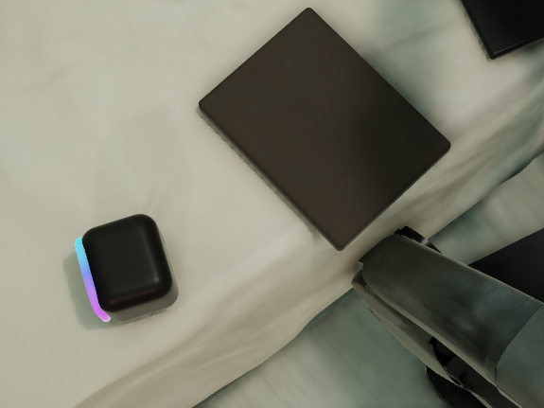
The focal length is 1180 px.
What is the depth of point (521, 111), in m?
1.210
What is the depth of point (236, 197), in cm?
113.2
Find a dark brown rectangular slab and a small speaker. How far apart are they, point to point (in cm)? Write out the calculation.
Dark brown rectangular slab: at (307, 136), depth ≈ 112.7 cm
Small speaker: at (123, 265), depth ≈ 103.2 cm
Gap in the image plane ≈ 19.8 cm
Depth gap = 112.7 − 103.2 = 9.5 cm
Straight-line distance = √(gap in the image plane² + depth gap²) = √(19.8² + 9.5²) = 22.0 cm
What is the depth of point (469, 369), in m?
1.324
